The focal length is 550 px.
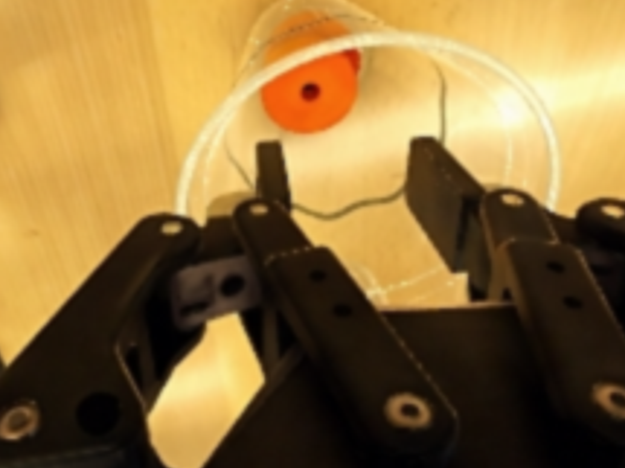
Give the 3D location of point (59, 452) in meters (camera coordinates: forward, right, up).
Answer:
(0.066, -0.030, -0.024)

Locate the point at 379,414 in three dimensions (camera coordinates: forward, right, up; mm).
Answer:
(69, 7, -20)

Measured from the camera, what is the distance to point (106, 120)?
22.5 centimetres

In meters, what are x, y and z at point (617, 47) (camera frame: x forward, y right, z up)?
(0.240, 0.126, 0.082)

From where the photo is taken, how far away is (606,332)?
8.4cm

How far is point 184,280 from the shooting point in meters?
0.11

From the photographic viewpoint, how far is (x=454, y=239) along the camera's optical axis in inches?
5.37

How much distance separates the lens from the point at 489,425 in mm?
77

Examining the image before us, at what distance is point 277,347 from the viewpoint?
9.9cm

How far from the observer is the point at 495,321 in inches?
3.72

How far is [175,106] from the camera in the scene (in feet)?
0.74

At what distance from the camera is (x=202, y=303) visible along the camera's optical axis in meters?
0.12
